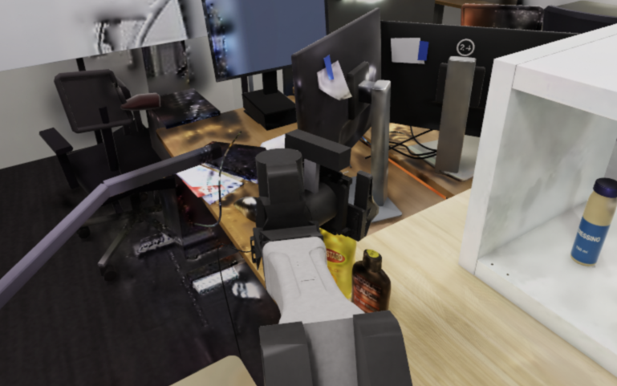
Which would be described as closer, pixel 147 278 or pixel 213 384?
pixel 213 384

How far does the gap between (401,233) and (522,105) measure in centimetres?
38.2

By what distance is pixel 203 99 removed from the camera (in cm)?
197.3

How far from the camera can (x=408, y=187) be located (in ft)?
4.635

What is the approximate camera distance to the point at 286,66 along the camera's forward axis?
1.792 meters

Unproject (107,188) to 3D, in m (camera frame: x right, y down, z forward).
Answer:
(-0.358, -0.008, 0.792)

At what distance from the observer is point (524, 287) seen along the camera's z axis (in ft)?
2.739

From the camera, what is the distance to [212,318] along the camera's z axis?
1.932 m

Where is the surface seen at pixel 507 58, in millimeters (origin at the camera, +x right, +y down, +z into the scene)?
(303, -208, 711)

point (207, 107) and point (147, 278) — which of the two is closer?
point (207, 107)

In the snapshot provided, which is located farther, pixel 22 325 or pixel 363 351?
pixel 22 325

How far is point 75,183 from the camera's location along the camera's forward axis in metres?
1.958

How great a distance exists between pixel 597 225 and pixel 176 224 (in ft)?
5.623

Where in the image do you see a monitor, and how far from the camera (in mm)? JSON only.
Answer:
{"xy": [330, 87], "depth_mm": 1017}

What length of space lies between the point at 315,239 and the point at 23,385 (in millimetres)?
1711

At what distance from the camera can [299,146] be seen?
600mm

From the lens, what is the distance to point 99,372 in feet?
5.641

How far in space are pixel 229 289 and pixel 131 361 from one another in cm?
49.2
